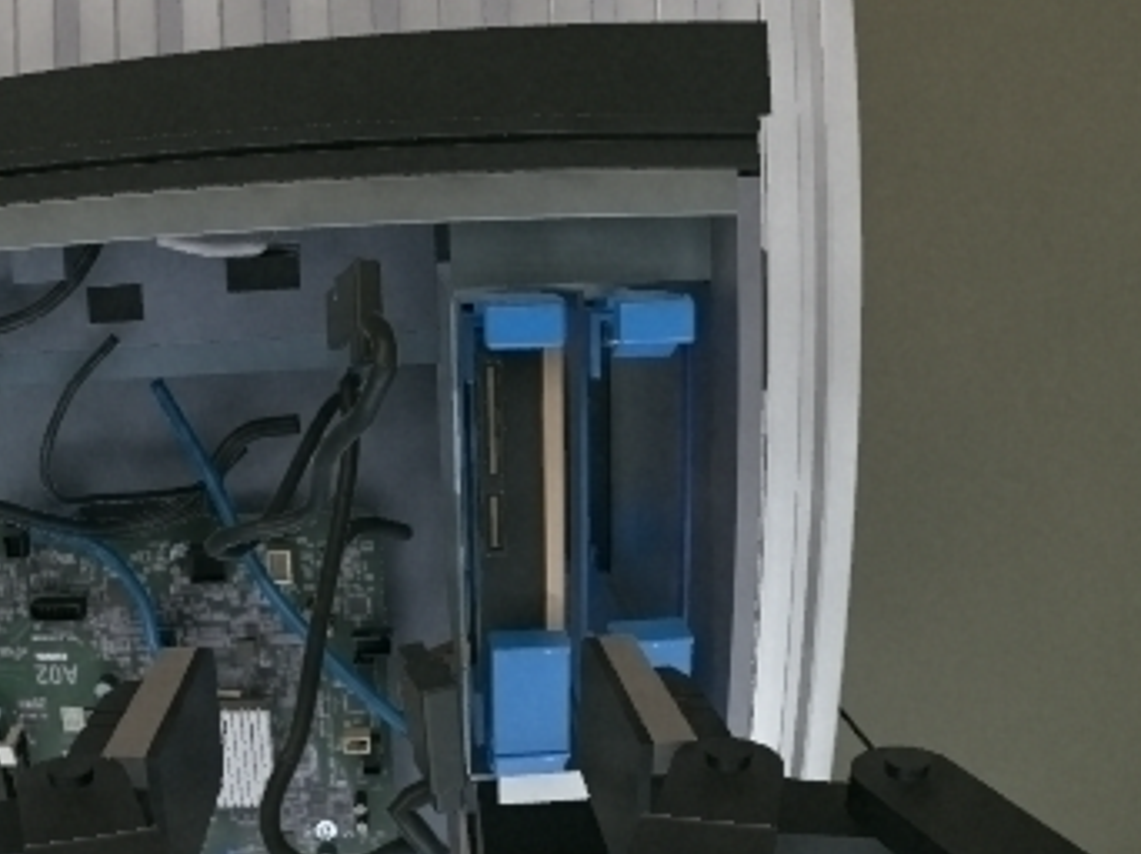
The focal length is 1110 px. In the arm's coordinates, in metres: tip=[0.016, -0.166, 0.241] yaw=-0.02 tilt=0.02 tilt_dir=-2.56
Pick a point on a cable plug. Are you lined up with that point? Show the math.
Cable plug: at (341, 325)
Spot straight below the gripper: (403, 408)
Error right in the image ≈ -0.009 m
Error up in the image ≈ 0.049 m
Image right, in the arm's axes = (cos(yaw), sin(yaw)) = (cos(-0.02), sin(-0.02)) = (1.000, -0.020)
Image up, in the arm's axes = (-sin(yaw), cos(yaw)) = (0.020, 1.000)
Move = error right * image right + error up * image up = -0.009 * (1.000, -0.020) + 0.049 * (0.020, 1.000) = (-0.008, 0.049) m
New position = tip + move = (0.016, -0.166) + (-0.008, 0.049) = (0.008, -0.117) m
Distance to move = sqrt((-0.008)^2 + 0.049^2) = 0.050 m
Lined up (within 0.02 m)? 0.050 >= 0.02, so no
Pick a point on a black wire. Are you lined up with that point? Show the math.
Black wire: at (385, 351)
Spot straight below the gripper: (403, 408)
Error right in the image ≈ -0.001 m
Error up in the image ≈ 0.046 m
Image right, in the arm's axes = (cos(yaw), sin(yaw)) = (cos(-0.02), sin(-0.02)) = (1.000, -0.020)
Image up, in the arm's axes = (-sin(yaw), cos(yaw)) = (0.020, 1.000)
Move = error right * image right + error up * image up = -0.001 * (1.000, -0.020) + 0.046 * (0.020, 1.000) = (0.000, 0.046) m
New position = tip + move = (0.016, -0.166) + (0.000, 0.046) = (0.016, -0.120) m
Distance to move = sqrt(0.000^2 + 0.046^2) = 0.046 m
Lined up (within 0.02 m)? 0.046 >= 0.02, so no
